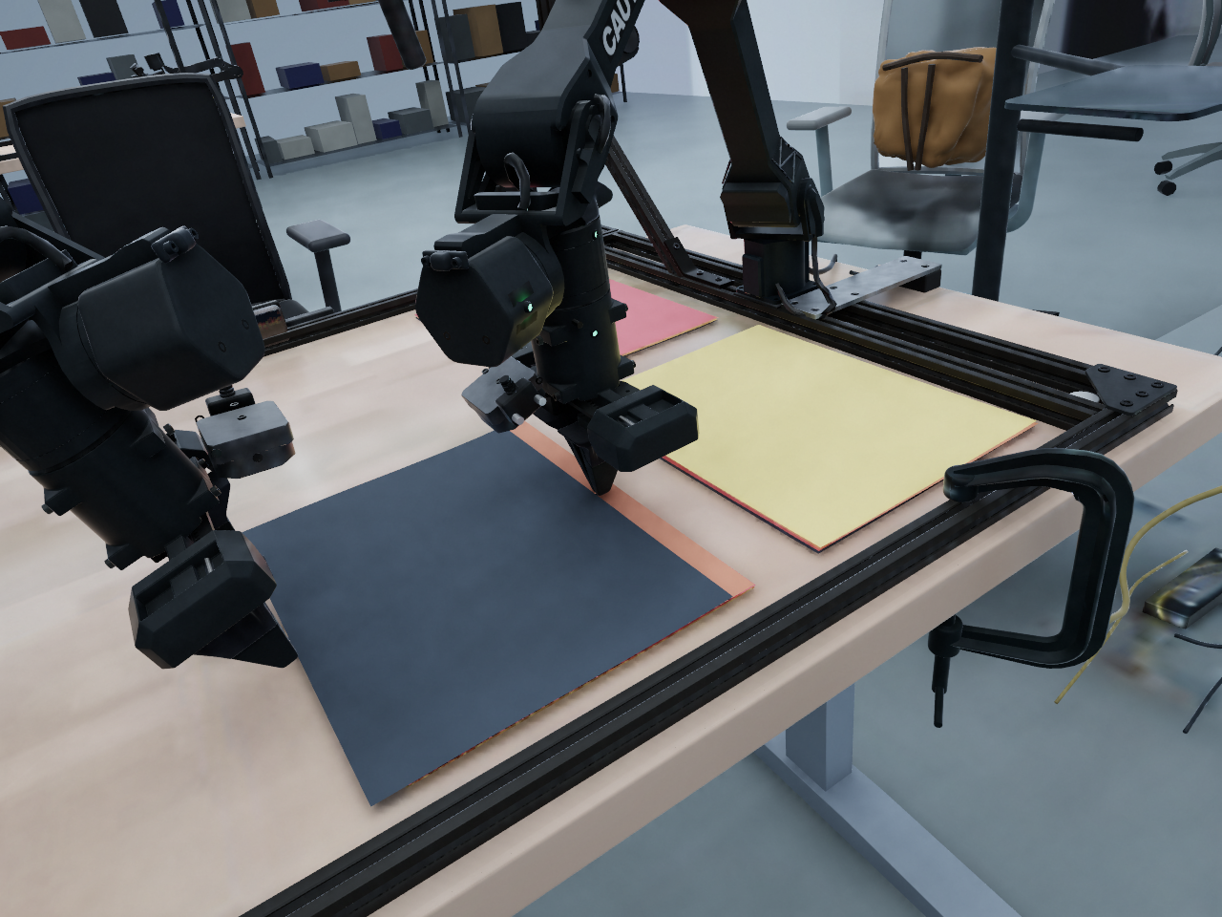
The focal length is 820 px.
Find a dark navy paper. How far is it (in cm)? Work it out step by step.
Position in the image: (443, 544)
Edge pixels: (304, 670), (602, 499)
Apparent span = √((602 - 304)² + (670 - 499)²) = 344 px
Physical span ≈ 22.8 cm
Depth = focal length × physical span / apparent span = 820 × 22.8 / 344 = 54.3 cm
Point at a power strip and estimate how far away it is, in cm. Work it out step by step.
Position in the image: (1189, 601)
Edge pixels: (1178, 575), (1206, 613)
Apparent span = √((1206 - 1178)² + (613 - 575)²) = 47 px
Physical span ≈ 8.5 cm
Depth = focal length × physical span / apparent span = 820 × 8.5 / 47 = 148.3 cm
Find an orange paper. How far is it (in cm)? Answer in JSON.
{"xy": [668, 535], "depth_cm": 55.7}
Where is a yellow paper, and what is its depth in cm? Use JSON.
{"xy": [789, 442], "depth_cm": 64.1}
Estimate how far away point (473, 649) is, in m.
0.48
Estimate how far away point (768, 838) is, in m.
1.23
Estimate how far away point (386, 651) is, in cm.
49.1
